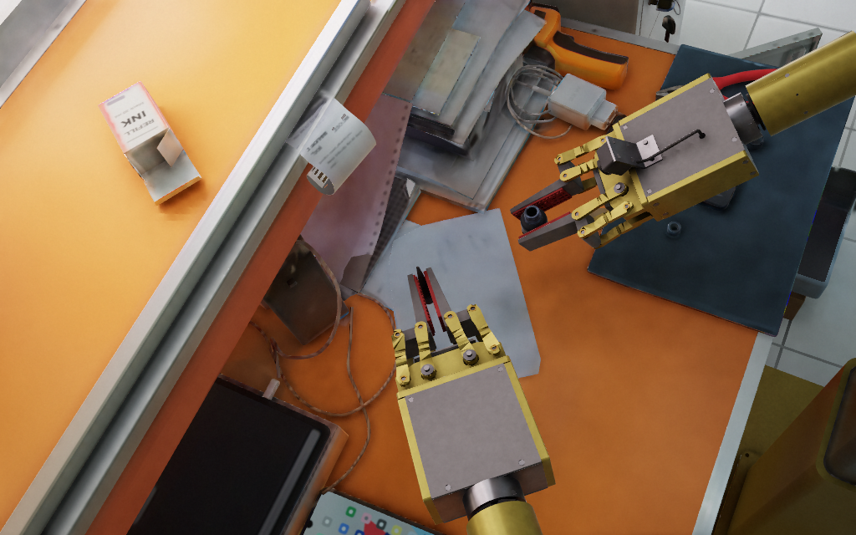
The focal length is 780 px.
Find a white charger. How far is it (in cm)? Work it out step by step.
Location: (565, 102)
Endpoints: (555, 138), (574, 76)
Span in pixels = √((574 − 555)² + (138 − 76)²) = 65 px
True span ≈ 8.1 cm
Depth = focal length × true span ÷ span in pixels = 780 × 8.1 ÷ 65 = 97.2 cm
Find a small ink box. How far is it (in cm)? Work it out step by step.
Location: (148, 155)
Endpoints: (125, 156), (171, 128)
Span in pixels = √((171 − 125)² + (156 − 128)²) = 54 px
True span ≈ 4.2 cm
Depth = focal length × true span ÷ span in pixels = 780 × 4.2 ÷ 54 = 60.7 cm
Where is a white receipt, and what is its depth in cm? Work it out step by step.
Location: (337, 152)
Endpoints: (306, 177), (357, 118)
Span in pixels = √((357 − 306)² + (177 − 118)²) = 78 px
True span ≈ 6.4 cm
Depth = focal length × true span ÷ span in pixels = 780 × 6.4 ÷ 78 = 64.0 cm
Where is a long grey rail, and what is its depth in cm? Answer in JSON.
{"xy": [349, 13], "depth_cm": 66.2}
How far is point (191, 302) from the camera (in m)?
0.577
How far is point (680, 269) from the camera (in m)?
0.857
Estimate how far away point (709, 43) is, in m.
2.049
